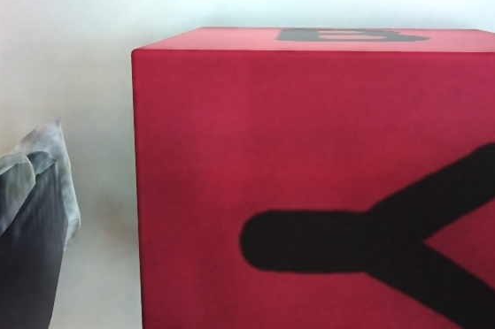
Prompt: I'm aiming for the spot at (79, 274): left or right from here?
Response: left

Prompt: How far past the fingertips, in the pointing direction, is the spot at (79, 274)?
Response: about 21 mm

Prompt: Quick one: is the spot at (103, 215) leftward of the tool tip? (yes/no)
Response: yes

